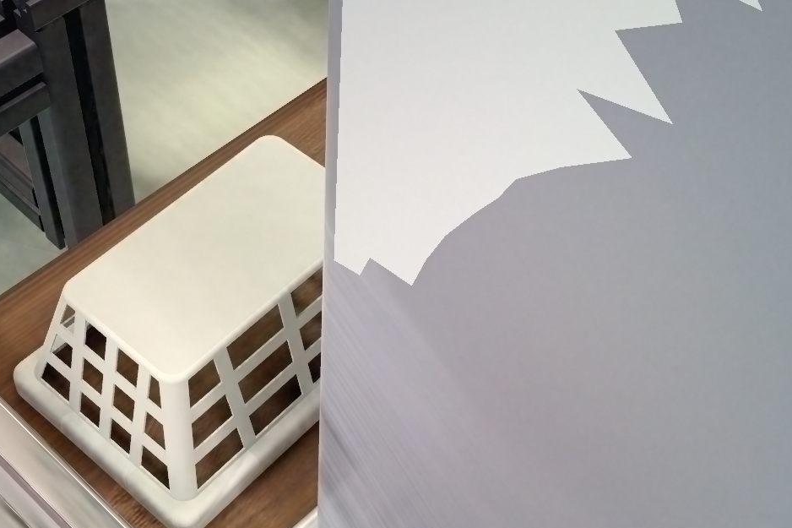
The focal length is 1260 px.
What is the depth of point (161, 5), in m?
0.828
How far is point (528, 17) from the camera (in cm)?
19.5
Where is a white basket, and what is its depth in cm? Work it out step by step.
Pixel: (235, 257)
Edges: (129, 235), (309, 428)
Size in pixels = √((309 − 129)² + (428 − 235)²) = 264 px
Physical size ≈ 10.0 cm
Depth = focal length × physical size / size in pixels = 1260 × 10.0 / 264 = 47.7 cm
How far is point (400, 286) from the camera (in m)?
0.274
